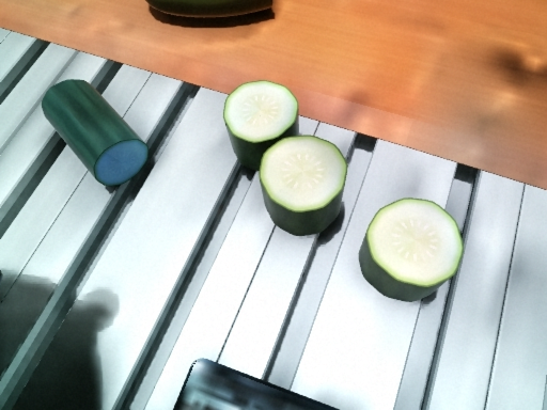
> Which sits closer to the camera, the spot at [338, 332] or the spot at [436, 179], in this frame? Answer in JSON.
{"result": "spot at [338, 332]"}
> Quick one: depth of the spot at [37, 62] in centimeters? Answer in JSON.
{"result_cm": 22}
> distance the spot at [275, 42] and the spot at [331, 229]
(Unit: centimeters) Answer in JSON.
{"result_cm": 10}
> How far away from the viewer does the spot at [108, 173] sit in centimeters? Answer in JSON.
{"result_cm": 17}
